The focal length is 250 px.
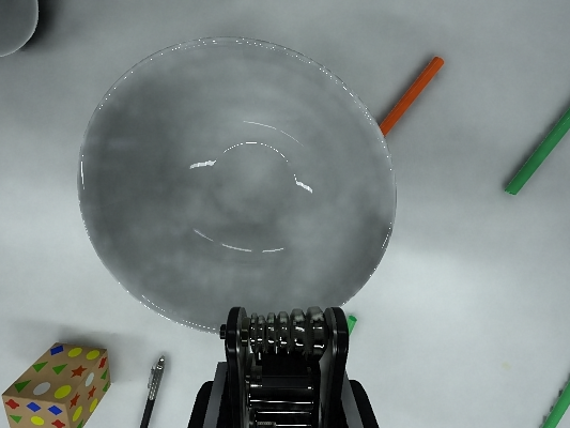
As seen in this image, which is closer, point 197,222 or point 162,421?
point 197,222

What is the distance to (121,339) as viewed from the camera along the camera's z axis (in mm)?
244

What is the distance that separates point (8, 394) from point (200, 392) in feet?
0.765

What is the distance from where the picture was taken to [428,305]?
0.790 feet

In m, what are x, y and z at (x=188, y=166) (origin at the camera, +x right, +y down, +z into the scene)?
(-0.070, -0.035, 0.174)

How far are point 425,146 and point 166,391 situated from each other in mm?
354

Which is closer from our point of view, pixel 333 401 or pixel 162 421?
pixel 333 401

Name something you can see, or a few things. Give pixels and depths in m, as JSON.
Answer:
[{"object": "patterned cube", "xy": [57, 402], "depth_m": 0.195}, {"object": "orange stick", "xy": [422, 79], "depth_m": 0.170}, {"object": "white bowl", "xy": [287, 194], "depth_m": 0.193}, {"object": "pen", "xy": [145, 423], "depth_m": 0.271}]

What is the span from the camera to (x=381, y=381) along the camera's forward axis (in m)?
0.272

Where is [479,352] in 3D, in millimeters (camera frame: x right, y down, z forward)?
(197, 141, 262)

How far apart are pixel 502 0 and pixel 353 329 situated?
273 millimetres

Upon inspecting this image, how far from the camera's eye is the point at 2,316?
23.0 cm

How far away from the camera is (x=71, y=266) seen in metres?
0.215

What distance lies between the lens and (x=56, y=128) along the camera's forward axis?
17.7cm

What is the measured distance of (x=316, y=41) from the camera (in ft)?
0.548

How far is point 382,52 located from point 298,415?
0.209m

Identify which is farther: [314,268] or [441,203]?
[441,203]

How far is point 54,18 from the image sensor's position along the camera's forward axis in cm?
15.6
